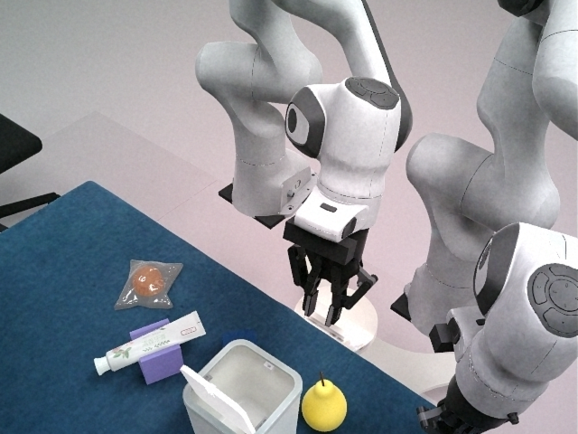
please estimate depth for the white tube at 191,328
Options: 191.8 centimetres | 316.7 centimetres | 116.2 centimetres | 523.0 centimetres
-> 116.2 centimetres
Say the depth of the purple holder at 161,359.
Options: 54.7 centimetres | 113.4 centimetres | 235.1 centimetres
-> 113.4 centimetres
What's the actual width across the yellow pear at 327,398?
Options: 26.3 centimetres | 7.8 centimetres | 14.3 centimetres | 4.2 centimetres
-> 7.8 centimetres
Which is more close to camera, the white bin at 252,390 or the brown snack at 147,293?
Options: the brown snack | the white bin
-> the white bin
